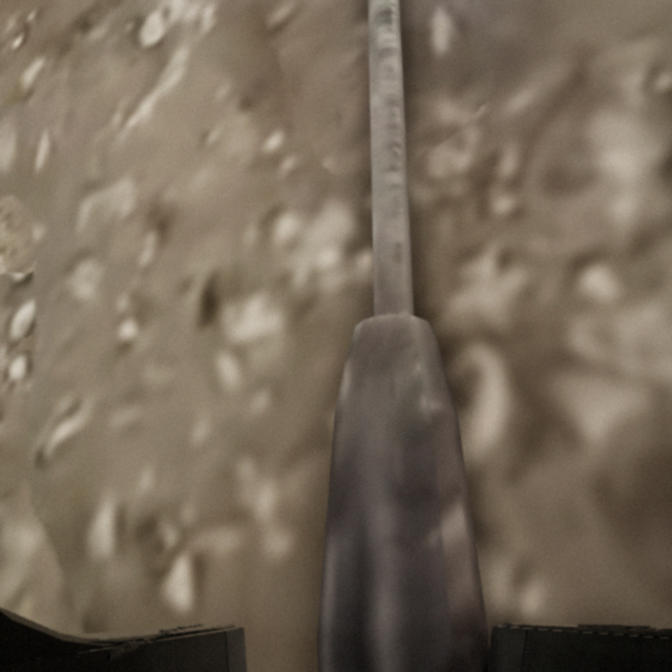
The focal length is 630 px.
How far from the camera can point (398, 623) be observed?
96 millimetres

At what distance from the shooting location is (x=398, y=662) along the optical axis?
9.4cm

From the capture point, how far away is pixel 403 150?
0.471ft

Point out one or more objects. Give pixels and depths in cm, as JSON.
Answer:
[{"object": "screwdriver", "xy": [403, 470], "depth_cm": 10.5}]

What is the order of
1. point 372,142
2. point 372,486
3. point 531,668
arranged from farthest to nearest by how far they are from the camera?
point 372,142
point 372,486
point 531,668

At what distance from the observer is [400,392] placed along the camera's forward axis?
0.11 meters

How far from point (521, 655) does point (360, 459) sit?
39mm

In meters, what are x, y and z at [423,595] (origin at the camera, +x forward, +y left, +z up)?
(0.097, -0.014, -0.040)

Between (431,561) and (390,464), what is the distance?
0.02 m

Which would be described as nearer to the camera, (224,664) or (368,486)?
(224,664)

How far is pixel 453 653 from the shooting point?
0.10 metres

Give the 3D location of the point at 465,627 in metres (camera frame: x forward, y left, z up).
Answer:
(0.098, -0.020, -0.046)

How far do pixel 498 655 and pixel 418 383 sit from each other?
1.77 inches

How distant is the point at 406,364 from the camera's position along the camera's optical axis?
0.12 m

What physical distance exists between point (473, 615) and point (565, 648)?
0.03 metres

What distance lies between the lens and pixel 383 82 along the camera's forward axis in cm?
15.0

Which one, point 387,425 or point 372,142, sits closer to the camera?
point 387,425

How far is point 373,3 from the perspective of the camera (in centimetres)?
16.1
